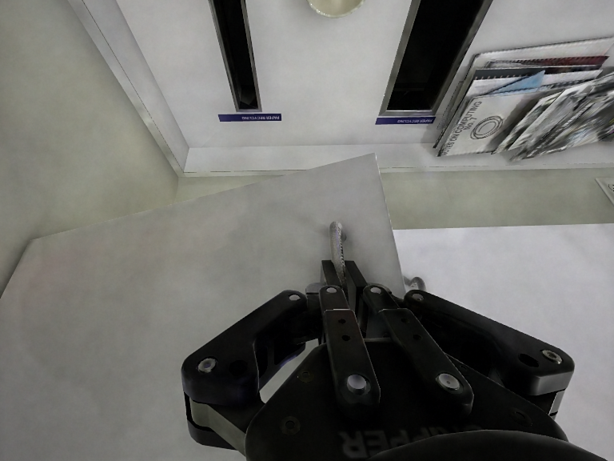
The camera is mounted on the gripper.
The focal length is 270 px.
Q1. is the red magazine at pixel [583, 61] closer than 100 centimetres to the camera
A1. yes

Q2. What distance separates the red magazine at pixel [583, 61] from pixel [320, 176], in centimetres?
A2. It's about 84 centimetres.

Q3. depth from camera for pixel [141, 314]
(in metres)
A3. Somewhere near 0.23 metres.

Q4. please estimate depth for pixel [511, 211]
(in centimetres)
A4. 77 centimetres.

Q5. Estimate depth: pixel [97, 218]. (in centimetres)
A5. It's 47 centimetres away.

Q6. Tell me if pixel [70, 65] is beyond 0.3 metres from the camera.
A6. yes

